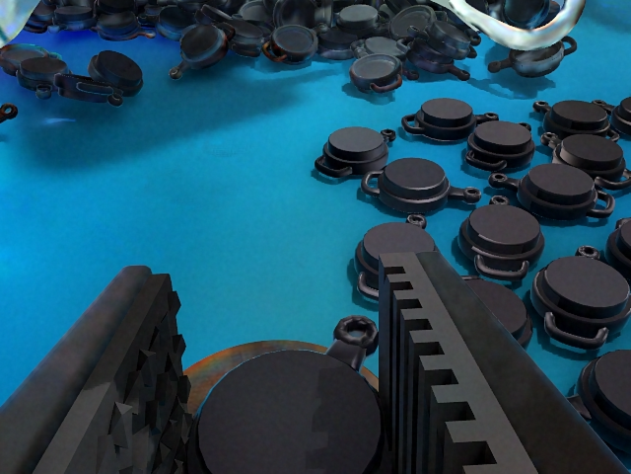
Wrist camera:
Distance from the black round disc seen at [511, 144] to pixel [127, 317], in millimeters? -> 184 mm.
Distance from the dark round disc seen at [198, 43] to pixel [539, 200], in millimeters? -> 182 mm.
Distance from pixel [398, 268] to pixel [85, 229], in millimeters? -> 160 mm.
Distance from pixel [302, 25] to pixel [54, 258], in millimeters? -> 190 mm.
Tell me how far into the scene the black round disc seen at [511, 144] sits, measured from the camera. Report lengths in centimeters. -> 21.0 cm.
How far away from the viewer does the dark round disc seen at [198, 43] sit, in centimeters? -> 28.4 cm.
